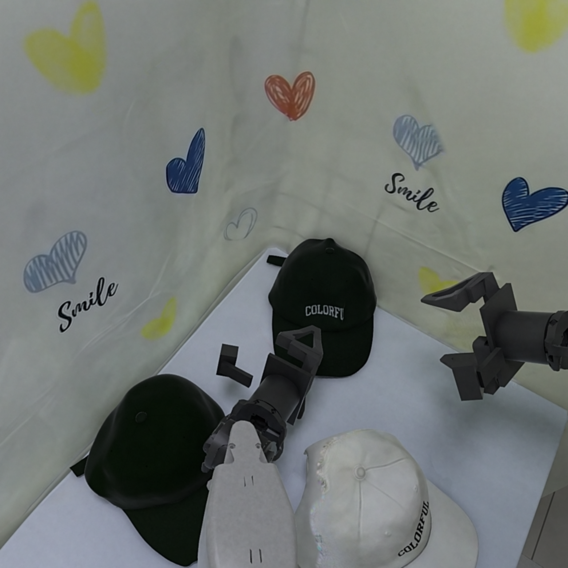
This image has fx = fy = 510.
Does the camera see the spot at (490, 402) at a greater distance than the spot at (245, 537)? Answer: yes
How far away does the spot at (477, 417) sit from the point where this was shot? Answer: It's roughly 82.3 centimetres from the lens.
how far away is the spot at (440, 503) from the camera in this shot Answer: 70.7 centimetres or so.
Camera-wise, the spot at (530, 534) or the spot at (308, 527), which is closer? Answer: It looks like the spot at (308, 527) is nearer.
